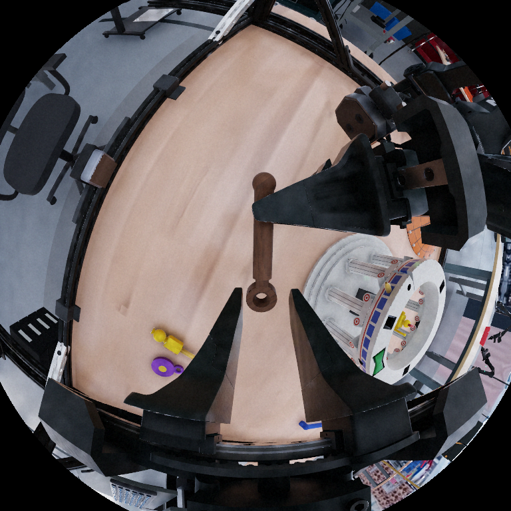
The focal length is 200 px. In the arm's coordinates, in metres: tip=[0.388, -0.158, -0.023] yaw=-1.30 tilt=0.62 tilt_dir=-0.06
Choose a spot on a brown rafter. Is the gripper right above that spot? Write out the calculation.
Brown rafter: pixel (261, 257)
Spot straight below the gripper: (257, 285)
Offset right in the picture ≈ 0.002 m
Offset up in the picture ≈ 0.019 m
Picture right, in the arm's axes = (cos(yaw), sin(yaw)) = (cos(-1.30), sin(-1.30)) = (0.267, -0.964)
Picture up, in the arm's axes = (-sin(yaw), cos(yaw)) = (0.964, 0.267)
Move = offset right · picture right + offset up · picture up = 0.002 · (0.267, -0.964) + 0.019 · (0.964, 0.267) = (0.019, 0.003) m
Goal = tip + move = (0.388, -0.158) + (0.019, 0.003) = (0.407, -0.155) m
Distance to move = √(0.019² + 0.003²) = 0.019 m
Lined up (within 0.02 m)? 0.019 < 0.02, so yes
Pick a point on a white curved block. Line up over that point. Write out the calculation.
White curved block: pixel (383, 304)
Spot straight below the gripper: (257, 285)
Offset right in the picture ≈ 0.137 m
Offset up in the picture ≈ -0.036 m
Picture right, in the arm's axes = (cos(yaw), sin(yaw)) = (cos(-1.30), sin(-1.30)) = (0.267, -0.964)
Picture up, in the arm's axes = (-sin(yaw), cos(yaw)) = (0.964, 0.267)
Move = offset right · picture right + offset up · picture up = 0.137 · (0.267, -0.964) + (-0.036) · (0.964, 0.267) = (0.002, -0.142) m
Goal = tip + move = (0.388, -0.158) + (0.002, -0.142) = (0.390, -0.300) m
Distance to move = √(0.002² + (-0.142)²) = 0.142 m
Lined up already (within 0.02 m)? 0.142 ≥ 0.02, so no
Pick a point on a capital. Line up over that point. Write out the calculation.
Capital: pixel (366, 307)
Spot straight below the gripper: (257, 285)
Offset right in the picture ≈ 0.134 m
Offset up in the picture ≈ -0.047 m
Picture right, in the arm's axes = (cos(yaw), sin(yaw)) = (cos(-1.30), sin(-1.30)) = (0.267, -0.964)
Picture up, in the arm's axes = (-sin(yaw), cos(yaw)) = (0.964, 0.267)
Move = offset right · picture right + offset up · picture up = 0.134 · (0.267, -0.964) + (-0.047) · (0.964, 0.267) = (-0.010, -0.142) m
Goal = tip + move = (0.388, -0.158) + (-0.010, -0.142) = (0.378, -0.300) m
Distance to move = √((-0.010)² + (-0.142)²) = 0.142 m
Lined up already (within 0.02 m)? 0.142 ≥ 0.02, so no
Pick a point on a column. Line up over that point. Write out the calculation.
Column: pixel (356, 307)
Spot straight below the gripper: (257, 285)
Offset right in the picture ≈ 0.135 m
Offset up in the picture ≈ -0.053 m
Picture right, in the arm's axes = (cos(yaw), sin(yaw)) = (cos(-1.30), sin(-1.30)) = (0.267, -0.964)
Picture up, in the arm's axes = (-sin(yaw), cos(yaw)) = (0.964, 0.267)
Move = offset right · picture right + offset up · picture up = 0.135 · (0.267, -0.964) + (-0.053) · (0.964, 0.267) = (-0.015, -0.144) m
Goal = tip + move = (0.388, -0.158) + (-0.015, -0.144) = (0.373, -0.302) m
Distance to move = √((-0.015)² + (-0.144)²) = 0.145 m
Lined up already (within 0.02 m)? 0.145 ≥ 0.02, so no
